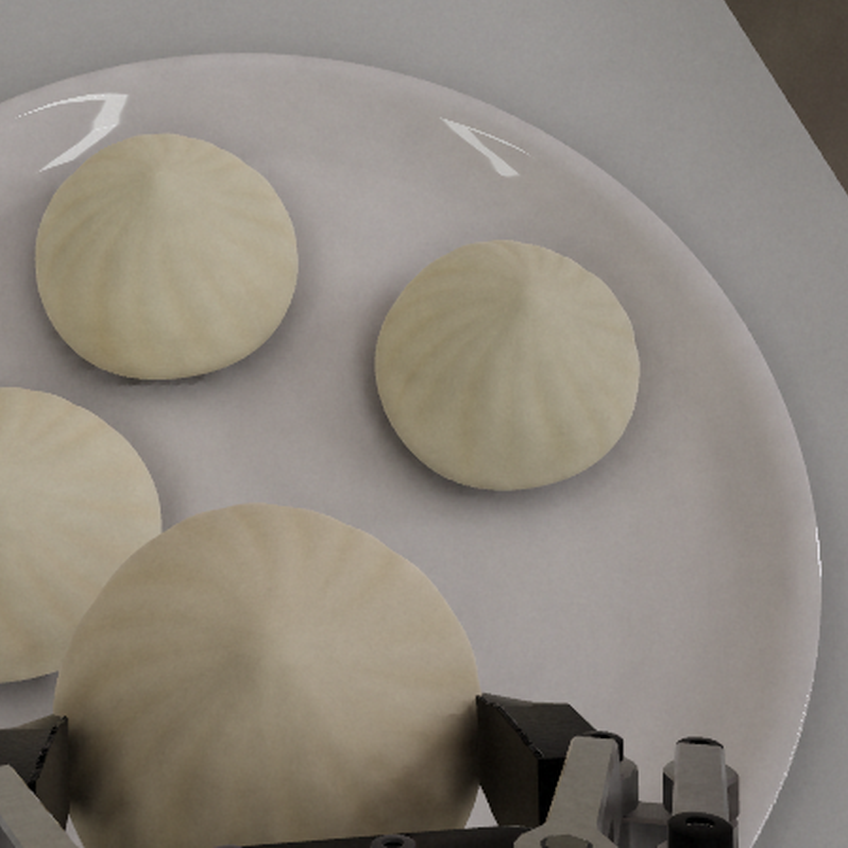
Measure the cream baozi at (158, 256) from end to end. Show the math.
Real size ≈ 8.0 cm
Endpoints: (35, 256), (298, 256)
Apparent size = 298 − 35 = 263 px
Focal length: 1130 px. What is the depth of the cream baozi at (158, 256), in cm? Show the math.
Distance = focal length × real size / apparent size = 1130 × 8.0 / 263 = 34.4 cm
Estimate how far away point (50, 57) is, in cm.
42.8
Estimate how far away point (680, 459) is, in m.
0.34
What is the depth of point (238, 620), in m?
0.19
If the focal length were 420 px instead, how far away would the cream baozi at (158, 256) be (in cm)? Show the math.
Distance = focal length × real size / apparent size = 420 × 8.0 / 263 = 12.8 cm
